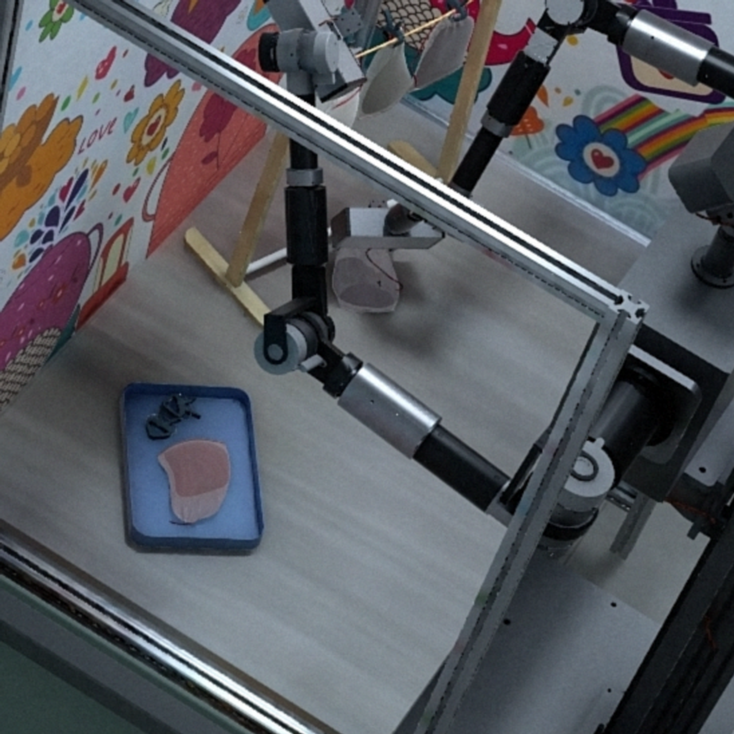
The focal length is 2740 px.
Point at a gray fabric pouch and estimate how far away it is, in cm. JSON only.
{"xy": [395, 83], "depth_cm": 398.5}
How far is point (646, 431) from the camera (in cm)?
341.5
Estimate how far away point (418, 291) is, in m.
4.220
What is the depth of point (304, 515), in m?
3.899
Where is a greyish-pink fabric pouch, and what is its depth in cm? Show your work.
Location: (371, 287)
Edges: (332, 280), (397, 280)
Apparent size = 397 - 332 = 65 px
Actual size ≈ 10.2 cm
Distance from the camera = focal length × actual size / apparent size = 2740 × 10.2 / 65 = 430.0 cm
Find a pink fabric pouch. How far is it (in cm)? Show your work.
Location: (198, 494)
Edges: (170, 485), (230, 474)
Apparent size = √((230 - 170)² + (485 - 474)²) = 61 px
Actual size ≈ 8.8 cm
Distance from the camera = focal length × actual size / apparent size = 2740 × 8.8 / 61 = 395.3 cm
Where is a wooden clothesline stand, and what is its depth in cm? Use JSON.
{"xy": [194, 241], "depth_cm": 414.3}
